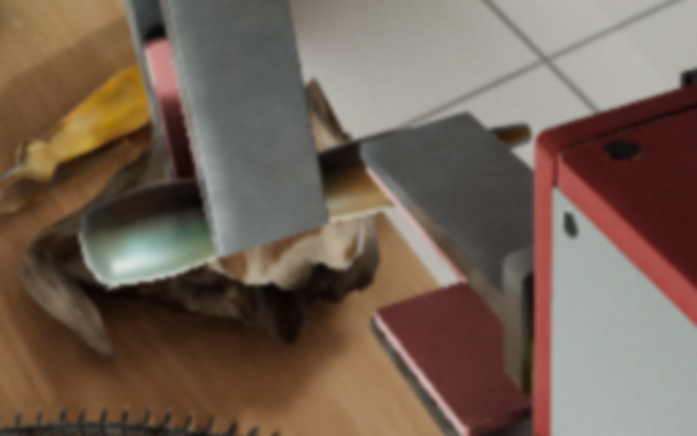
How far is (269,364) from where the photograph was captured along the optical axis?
840 mm

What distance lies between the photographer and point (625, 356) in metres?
0.26

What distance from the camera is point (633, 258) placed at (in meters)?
0.25

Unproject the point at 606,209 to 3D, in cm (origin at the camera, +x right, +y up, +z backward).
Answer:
(3.5, 0.1, -25.2)

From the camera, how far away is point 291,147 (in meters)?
0.37

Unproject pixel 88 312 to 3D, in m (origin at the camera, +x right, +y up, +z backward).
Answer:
(-0.118, -0.043, -0.814)

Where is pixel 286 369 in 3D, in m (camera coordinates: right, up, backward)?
(-0.029, -0.070, -0.839)

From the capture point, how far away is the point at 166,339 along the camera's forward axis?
845 mm

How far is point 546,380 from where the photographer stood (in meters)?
0.29

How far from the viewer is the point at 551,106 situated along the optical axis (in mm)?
2054

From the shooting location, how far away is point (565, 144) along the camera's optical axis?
0.860 ft

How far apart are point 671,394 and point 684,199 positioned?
2.6cm

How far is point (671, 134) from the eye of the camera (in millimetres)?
263

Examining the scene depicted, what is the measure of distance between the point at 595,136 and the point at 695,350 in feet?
0.12
